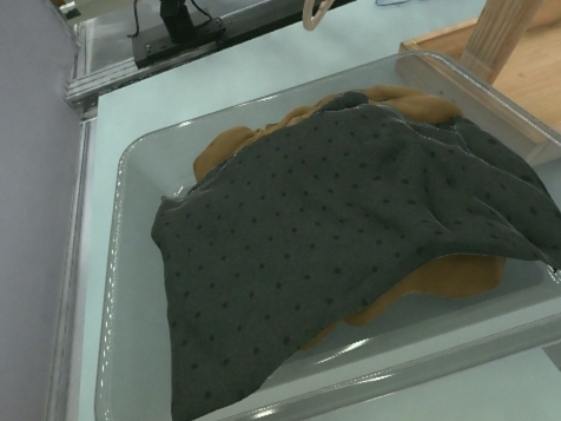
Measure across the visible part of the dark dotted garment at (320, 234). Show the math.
True size ≈ 35.4 cm
Opposite edges: (166, 298), (518, 154)
Apparent size = √((518 - 166)² + (298 - 154)²) = 380 px
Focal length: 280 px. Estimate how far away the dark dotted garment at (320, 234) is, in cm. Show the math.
Depth = focal length · true size / apparent size = 280 · 35.4 / 380 = 26.1 cm
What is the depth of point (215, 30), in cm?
66.1
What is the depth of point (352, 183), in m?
0.268
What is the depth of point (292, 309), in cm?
20.8
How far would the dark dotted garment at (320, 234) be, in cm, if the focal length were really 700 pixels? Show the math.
Depth = focal length · true size / apparent size = 700 · 35.4 / 380 = 65.2 cm
